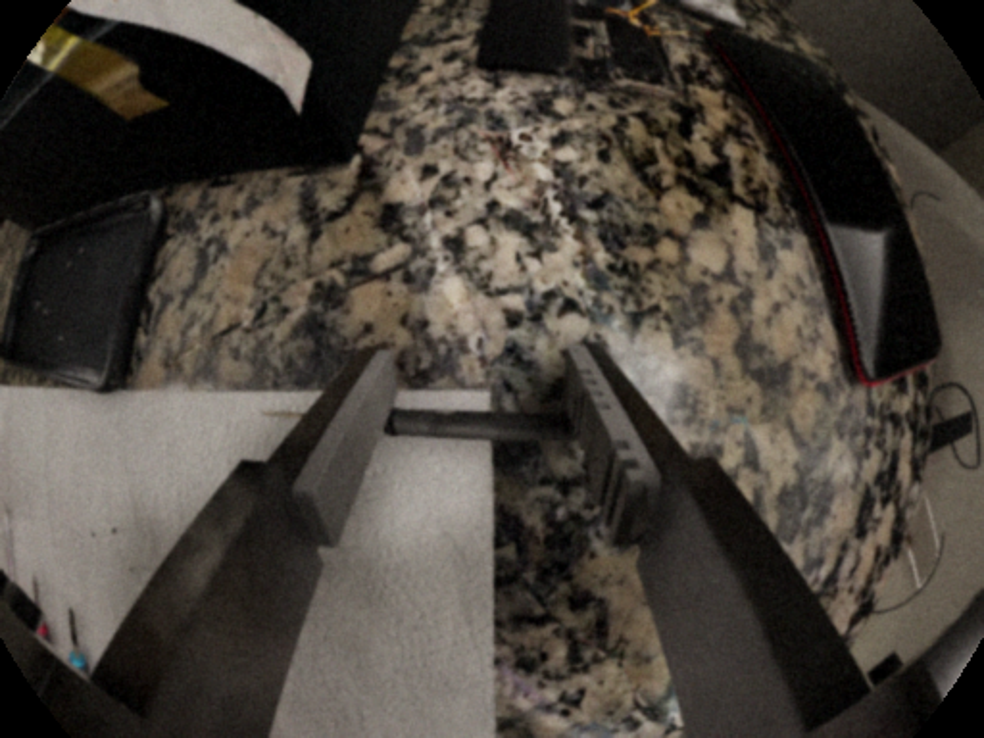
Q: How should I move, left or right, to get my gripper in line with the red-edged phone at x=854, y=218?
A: right
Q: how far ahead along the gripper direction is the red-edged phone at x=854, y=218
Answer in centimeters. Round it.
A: 3cm
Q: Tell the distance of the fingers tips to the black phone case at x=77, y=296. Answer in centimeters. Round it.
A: 17cm
